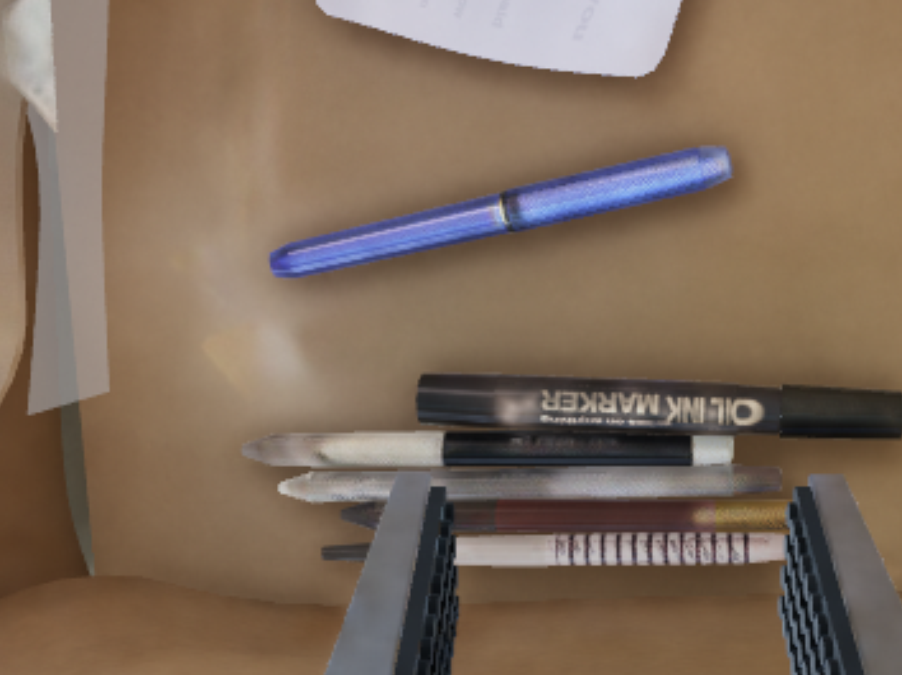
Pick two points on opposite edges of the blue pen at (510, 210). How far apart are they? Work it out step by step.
Real size ~ 12.5 cm
Endpoints: (270, 265), (703, 167)
Apparent size = sqrt((703 - 270)**2 + (265 - 167)**2) = 444 px
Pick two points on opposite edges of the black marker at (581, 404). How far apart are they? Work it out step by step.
Real size ~ 10.8 cm
Endpoints: (415, 399), (812, 412)
Apparent size = sqrt((812 - 415)**2 + (412 - 399)**2) = 397 px
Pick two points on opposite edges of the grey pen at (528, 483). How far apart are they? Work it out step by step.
Real size ~ 14.3 cm
Endpoints: (278, 488), (782, 479)
Apparent size = sqrt((782 - 278)**2 + (488 - 479)**2) = 504 px
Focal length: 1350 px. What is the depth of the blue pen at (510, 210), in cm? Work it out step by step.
Depth = focal length * real size / apparent size = 1350 * 12.5 / 444 = 38.0 cm
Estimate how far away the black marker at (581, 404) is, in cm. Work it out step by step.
Depth = focal length * real size / apparent size = 1350 * 10.8 / 397 = 36.7 cm
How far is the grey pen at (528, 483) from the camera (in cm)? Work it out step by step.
Depth = focal length * real size / apparent size = 1350 * 14.3 / 504 = 38.3 cm
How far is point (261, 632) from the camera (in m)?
0.354
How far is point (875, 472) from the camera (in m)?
0.374
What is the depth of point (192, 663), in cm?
28.2
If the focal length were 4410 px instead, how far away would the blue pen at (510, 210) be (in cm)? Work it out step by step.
Depth = focal length * real size / apparent size = 4410 * 12.5 / 444 = 124.2 cm
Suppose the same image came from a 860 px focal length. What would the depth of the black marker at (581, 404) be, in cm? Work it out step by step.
Depth = focal length * real size / apparent size = 860 * 10.8 / 397 = 23.4 cm
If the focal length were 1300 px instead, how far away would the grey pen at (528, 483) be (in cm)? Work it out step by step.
Depth = focal length * real size / apparent size = 1300 * 14.3 / 504 = 36.9 cm
